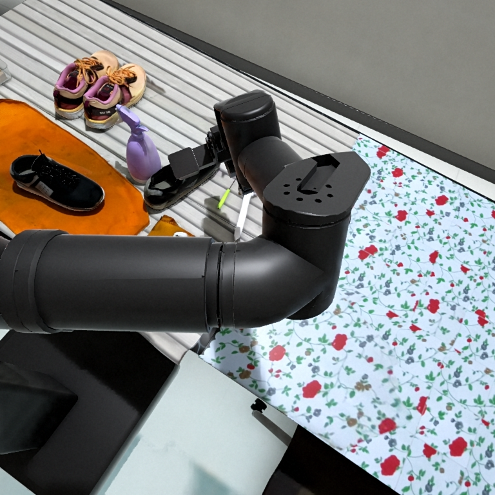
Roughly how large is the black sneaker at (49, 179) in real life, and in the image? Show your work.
Real size ≈ 22.1 cm
Edges: (14, 159), (97, 207)
Size in pixels = √((97 - 14)² + (207 - 159)²) = 96 px
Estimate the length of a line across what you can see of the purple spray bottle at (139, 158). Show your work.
Real size ≈ 8.1 cm
Edges: (126, 161), (159, 155)
Size in pixels = √((159 - 126)² + (161 - 155)²) = 34 px
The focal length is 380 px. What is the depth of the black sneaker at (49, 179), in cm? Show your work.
Depth = focal length · real size / size in pixels = 380 · 22.1 / 96 = 87.5 cm
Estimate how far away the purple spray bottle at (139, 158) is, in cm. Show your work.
Depth = focal length · real size / size in pixels = 380 · 8.1 / 34 = 90.5 cm
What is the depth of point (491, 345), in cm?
90.5
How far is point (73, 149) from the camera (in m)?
1.022
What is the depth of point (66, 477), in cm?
116.5
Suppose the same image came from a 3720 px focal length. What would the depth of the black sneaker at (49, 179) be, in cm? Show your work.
Depth = focal length · real size / size in pixels = 3720 · 22.1 / 96 = 856.4 cm
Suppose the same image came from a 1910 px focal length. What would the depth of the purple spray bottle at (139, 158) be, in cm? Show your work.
Depth = focal length · real size / size in pixels = 1910 · 8.1 / 34 = 455.0 cm
